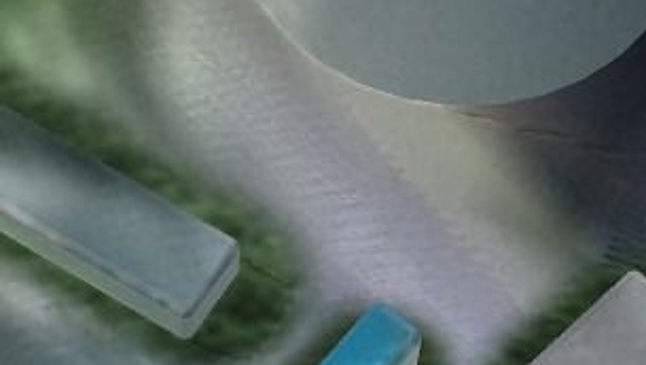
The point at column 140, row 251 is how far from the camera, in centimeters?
37.3 centimeters
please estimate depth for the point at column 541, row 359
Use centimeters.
35.2 centimeters
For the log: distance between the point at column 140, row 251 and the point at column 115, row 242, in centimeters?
0.3 centimeters
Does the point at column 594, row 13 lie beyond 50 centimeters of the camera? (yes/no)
no
